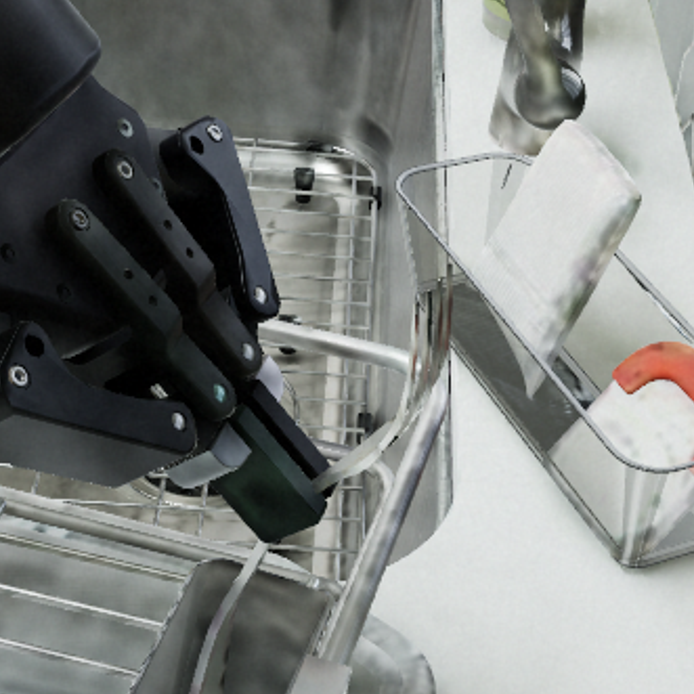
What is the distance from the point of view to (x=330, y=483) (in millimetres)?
442

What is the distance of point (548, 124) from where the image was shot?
84.7cm

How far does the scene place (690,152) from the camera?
0.94 metres

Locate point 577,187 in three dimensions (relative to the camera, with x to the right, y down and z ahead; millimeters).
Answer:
(101, -70, 741)

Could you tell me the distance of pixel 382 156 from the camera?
132.6cm

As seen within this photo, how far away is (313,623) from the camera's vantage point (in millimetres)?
500

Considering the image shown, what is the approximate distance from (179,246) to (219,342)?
0.088 ft

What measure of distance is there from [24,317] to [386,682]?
0.28 meters

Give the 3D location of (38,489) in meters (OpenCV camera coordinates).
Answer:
(-0.190, 0.088, 1.071)

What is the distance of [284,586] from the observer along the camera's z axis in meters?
0.49

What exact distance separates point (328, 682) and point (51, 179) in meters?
0.15

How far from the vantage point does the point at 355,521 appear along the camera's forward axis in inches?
40.09

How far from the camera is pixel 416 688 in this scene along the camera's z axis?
62.7cm

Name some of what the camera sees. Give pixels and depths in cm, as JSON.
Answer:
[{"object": "wire grid", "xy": [326, 152], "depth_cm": 135.0}, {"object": "steel fork", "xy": [382, 443], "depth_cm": 41.5}, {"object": "metal dish rack", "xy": [118, 535], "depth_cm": 65.0}, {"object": "white sponge", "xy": [539, 294], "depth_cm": 74.8}]
